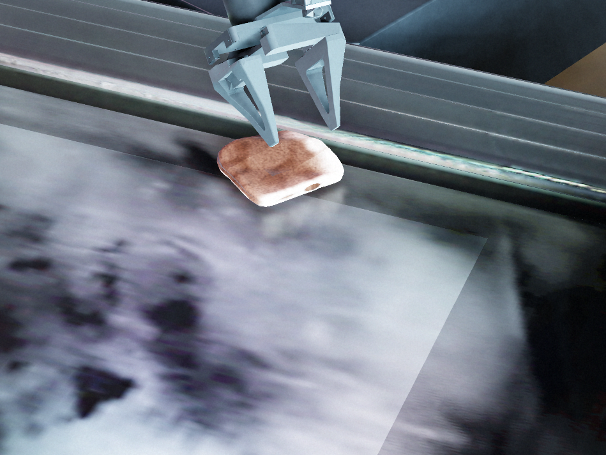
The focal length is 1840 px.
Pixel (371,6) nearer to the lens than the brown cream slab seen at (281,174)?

no

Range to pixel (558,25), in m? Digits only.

2.15

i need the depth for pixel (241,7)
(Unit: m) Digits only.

1.58

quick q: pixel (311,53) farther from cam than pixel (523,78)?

no

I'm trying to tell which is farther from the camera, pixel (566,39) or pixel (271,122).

pixel (566,39)

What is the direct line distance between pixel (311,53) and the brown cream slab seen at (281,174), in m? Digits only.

0.12

